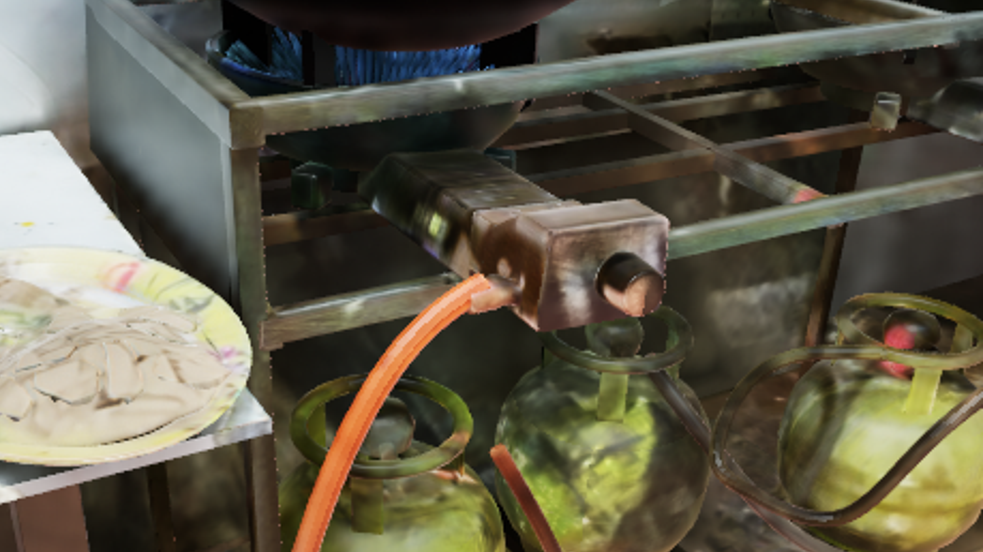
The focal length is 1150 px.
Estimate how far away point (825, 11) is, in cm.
110.8
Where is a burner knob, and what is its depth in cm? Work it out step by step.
Pixel: (628, 279)
Endpoints: (601, 263), (657, 305)
Size in pixels = √((657 - 601)² + (305 - 263)²) = 70 px
True size ≈ 4.4 cm
Depth = focal length · true size / size in pixels = 1150 · 4.4 / 70 = 72.3 cm
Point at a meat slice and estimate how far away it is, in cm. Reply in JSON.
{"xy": [121, 354], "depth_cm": 66.3}
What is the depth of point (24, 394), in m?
0.636
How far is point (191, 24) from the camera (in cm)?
117.8
